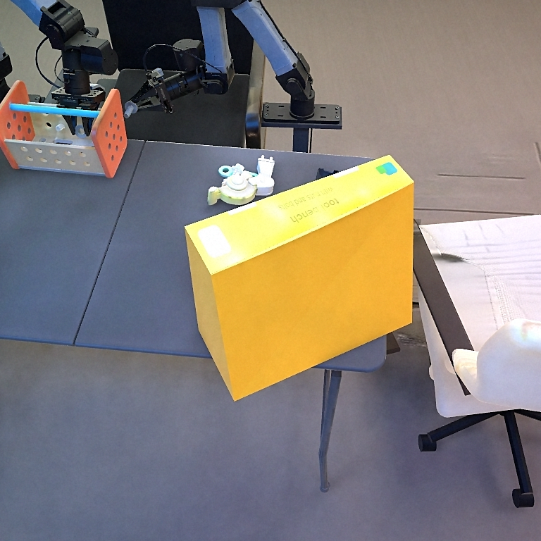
1. Could you figure out which of the spot at pixel (379, 100) and the spot at pixel (215, 383) is farther away?
spot at pixel (379, 100)
2. Tell me the distance from the camera to the spot at pixel (187, 56). Report lengths in feet.
5.0
3. For the spot at pixel (287, 79) and the spot at pixel (346, 237), which is farther from the camera?
spot at pixel (287, 79)
4. The yellow cardboard box located at (273, 289) is how far from the camera (feet)?
3.3
5. What's the range from the camera to the spot at pixel (279, 15) (feet)?
10.7
6. distance camera the spot at pixel (389, 279)
Report lengths in feet.
3.7
